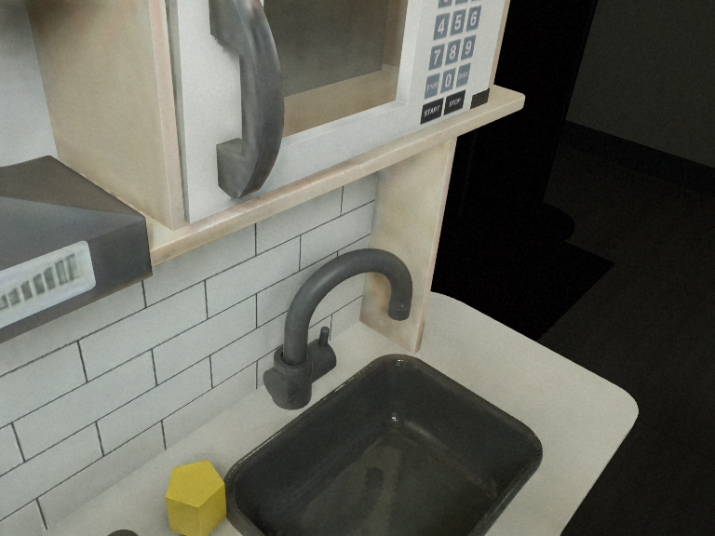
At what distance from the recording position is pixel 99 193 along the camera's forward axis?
0.905 ft

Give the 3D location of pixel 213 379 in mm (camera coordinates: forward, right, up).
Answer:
(519, -119, -92)

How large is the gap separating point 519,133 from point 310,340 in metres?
1.413

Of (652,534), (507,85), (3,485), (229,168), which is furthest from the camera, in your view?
(507,85)

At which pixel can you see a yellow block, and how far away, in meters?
(200, 512), 0.431 meters

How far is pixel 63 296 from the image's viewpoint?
0.250 metres

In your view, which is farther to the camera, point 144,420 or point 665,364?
point 665,364

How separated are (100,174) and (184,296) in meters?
0.150

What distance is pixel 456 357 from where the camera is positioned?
0.632 meters

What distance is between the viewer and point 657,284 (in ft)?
5.865

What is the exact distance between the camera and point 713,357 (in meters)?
1.535

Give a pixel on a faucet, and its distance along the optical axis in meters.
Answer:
(281, 383), 0.534 meters

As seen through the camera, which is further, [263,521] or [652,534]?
[652,534]

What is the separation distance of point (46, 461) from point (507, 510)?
33.9 centimetres

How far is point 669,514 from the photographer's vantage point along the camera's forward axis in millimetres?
1153

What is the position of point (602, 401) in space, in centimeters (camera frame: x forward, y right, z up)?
(59.6, 23.4, -12.7)

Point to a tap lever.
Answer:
(331, 358)

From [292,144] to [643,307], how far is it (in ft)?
5.215

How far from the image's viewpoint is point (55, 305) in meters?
0.249

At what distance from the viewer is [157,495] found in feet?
1.563

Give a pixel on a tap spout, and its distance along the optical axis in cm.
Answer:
[385,260], 52.7 cm
